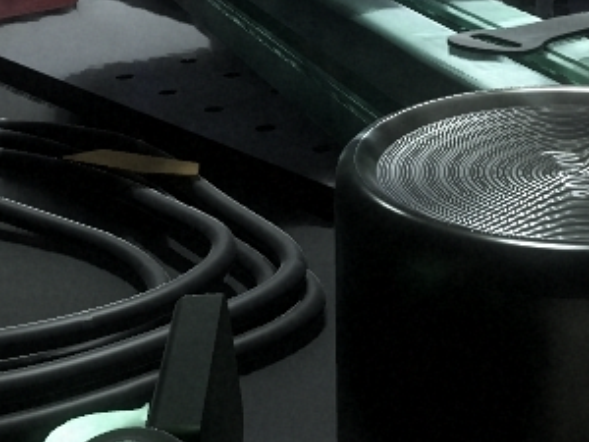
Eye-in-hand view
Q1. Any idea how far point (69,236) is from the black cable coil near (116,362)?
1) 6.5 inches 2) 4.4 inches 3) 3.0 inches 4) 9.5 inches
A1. 3) 3.0 inches

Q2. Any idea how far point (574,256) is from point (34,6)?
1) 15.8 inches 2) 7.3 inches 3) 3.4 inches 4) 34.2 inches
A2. 1) 15.8 inches

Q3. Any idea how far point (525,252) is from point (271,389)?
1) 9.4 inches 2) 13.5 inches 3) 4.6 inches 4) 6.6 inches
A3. 3) 4.6 inches

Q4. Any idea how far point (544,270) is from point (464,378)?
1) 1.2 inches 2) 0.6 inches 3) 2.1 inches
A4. 2) 0.6 inches

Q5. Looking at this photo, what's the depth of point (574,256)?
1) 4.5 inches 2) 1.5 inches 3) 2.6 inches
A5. 1) 4.5 inches

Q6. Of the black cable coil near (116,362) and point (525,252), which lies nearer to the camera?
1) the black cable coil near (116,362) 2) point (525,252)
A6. 2) point (525,252)

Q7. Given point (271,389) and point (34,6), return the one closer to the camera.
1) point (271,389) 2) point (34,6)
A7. 1) point (271,389)

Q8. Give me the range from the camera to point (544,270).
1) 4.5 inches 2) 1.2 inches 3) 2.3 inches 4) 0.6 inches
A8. 1) 4.5 inches

